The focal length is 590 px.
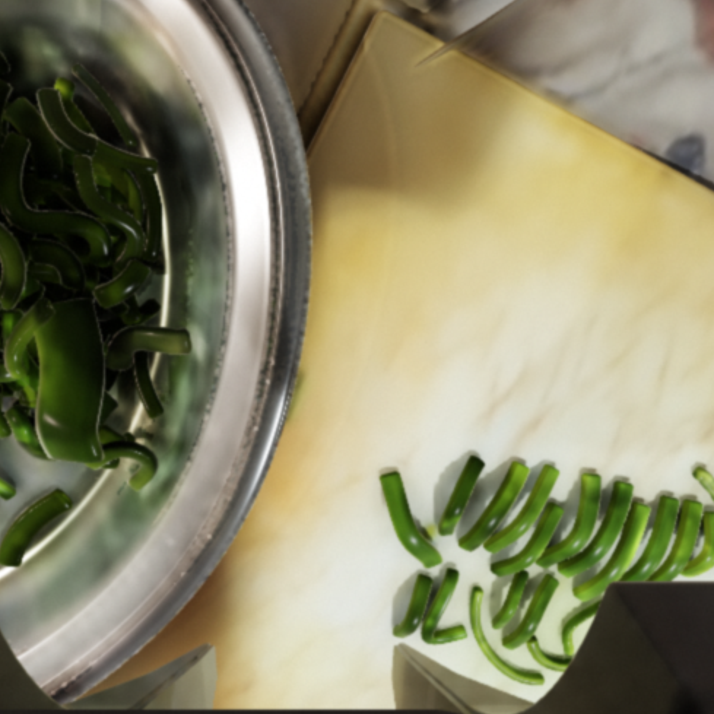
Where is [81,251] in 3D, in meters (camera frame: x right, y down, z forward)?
(-0.089, -0.034, 0.183)

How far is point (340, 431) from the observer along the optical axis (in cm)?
22.0

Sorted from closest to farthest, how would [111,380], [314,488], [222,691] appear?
[111,380]
[314,488]
[222,691]

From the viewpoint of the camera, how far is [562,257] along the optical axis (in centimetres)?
20.6

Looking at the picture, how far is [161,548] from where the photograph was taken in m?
0.206

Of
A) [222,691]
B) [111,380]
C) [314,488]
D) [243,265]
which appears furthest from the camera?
[222,691]

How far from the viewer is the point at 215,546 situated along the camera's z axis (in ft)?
0.661

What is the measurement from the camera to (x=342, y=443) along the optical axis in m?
0.222

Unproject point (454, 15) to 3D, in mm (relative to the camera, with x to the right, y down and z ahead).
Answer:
(31, -109, 184)

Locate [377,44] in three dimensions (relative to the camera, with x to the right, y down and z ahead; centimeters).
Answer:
(0.6, -9.5, 17.4)

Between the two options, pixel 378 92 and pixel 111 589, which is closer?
pixel 378 92

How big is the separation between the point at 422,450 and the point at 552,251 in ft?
0.280

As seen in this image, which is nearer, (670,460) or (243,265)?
(243,265)

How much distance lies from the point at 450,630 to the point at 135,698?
190 mm

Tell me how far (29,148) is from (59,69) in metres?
0.027

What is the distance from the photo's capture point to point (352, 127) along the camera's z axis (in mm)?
182

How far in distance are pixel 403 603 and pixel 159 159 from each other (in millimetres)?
196

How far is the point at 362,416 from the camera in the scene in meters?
0.219

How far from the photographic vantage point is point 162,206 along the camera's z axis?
19.1 centimetres

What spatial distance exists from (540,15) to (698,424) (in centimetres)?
16.0

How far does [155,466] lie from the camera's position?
0.195 m

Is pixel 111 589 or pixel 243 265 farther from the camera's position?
pixel 111 589

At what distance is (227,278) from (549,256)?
0.110 meters
